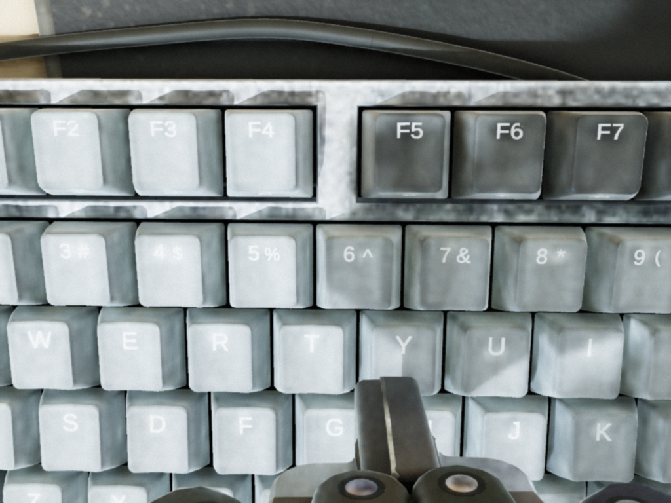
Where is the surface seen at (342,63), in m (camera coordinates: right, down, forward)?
(0.002, -0.045, 0.177)

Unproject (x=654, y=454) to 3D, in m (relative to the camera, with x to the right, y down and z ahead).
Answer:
(0.069, 0.044, 0.159)

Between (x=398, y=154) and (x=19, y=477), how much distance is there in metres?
0.111

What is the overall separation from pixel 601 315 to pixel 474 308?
31 mm

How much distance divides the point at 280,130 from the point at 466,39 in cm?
6.0

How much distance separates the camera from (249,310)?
161mm

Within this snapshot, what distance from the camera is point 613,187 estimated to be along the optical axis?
144mm

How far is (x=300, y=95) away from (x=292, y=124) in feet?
0.045

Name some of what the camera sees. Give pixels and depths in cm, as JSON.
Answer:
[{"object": "black keyboard cable", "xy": [398, 42], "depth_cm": 17.0}]

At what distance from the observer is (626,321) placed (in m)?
0.159

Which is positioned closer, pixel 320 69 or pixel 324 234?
pixel 324 234

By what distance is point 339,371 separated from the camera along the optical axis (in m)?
0.154

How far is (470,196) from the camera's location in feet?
0.495

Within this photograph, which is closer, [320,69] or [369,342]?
[369,342]

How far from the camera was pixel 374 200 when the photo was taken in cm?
15.9

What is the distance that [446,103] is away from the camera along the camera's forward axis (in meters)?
0.152

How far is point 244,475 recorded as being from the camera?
6.60 inches
